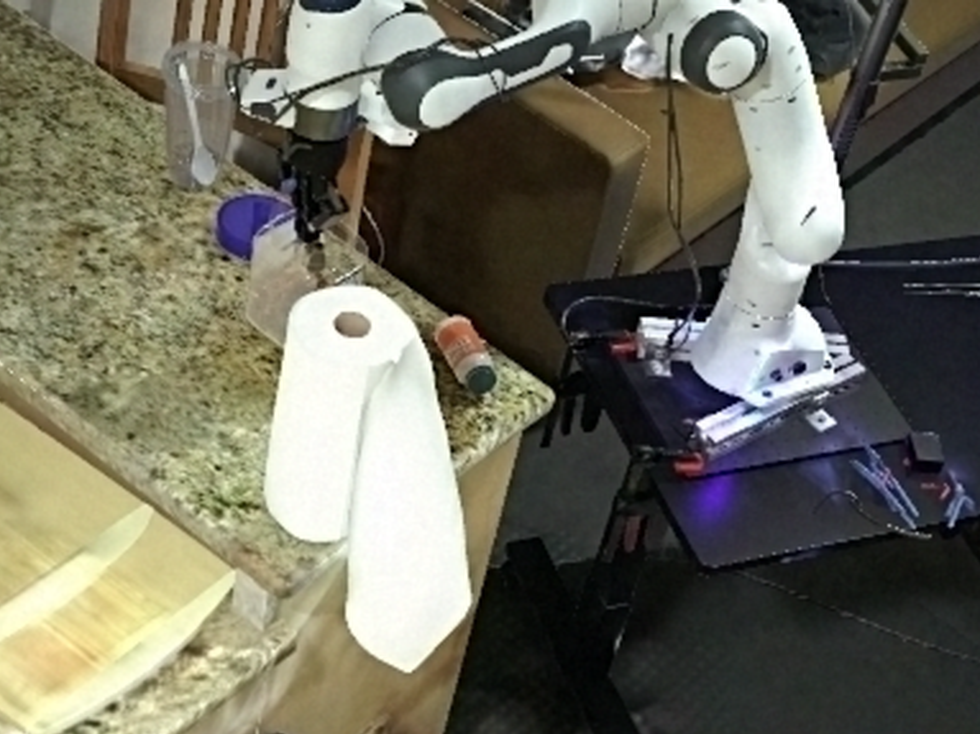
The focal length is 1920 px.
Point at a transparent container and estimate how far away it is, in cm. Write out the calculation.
Position in the image: (190, 101)
Endpoints: (200, 40), (200, 188)
Apparent size = 188 - 40 = 148 px
Real size ~ 19.4 cm
Depth = focal length * real size / apparent size = 1920 * 19.4 / 148 = 251.7 cm
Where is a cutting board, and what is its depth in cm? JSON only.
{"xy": [88, 579], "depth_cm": 222.4}
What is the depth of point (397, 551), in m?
2.176
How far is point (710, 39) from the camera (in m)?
2.306
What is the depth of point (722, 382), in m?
2.821
